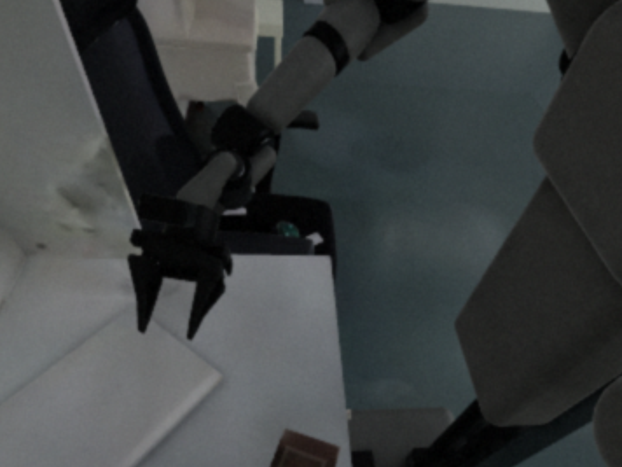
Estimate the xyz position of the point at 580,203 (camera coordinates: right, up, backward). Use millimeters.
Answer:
(204, 15, -310)

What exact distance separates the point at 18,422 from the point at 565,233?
2.392ft

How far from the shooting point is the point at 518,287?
42.4cm

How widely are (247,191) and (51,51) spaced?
11.83 inches

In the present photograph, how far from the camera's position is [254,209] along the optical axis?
4.660 feet

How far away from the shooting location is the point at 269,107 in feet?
1.73

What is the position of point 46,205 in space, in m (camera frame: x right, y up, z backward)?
(-0.445, 0.029, -0.714)

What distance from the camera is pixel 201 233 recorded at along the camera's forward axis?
1.488 ft

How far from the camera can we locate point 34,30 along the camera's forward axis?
542 millimetres

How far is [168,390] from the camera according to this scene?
1.963ft

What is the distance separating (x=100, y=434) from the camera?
1.782ft

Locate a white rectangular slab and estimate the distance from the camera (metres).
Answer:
[42,459], 0.514 metres

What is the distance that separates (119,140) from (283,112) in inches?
26.87

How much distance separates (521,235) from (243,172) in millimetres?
313

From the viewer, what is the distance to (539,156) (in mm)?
372
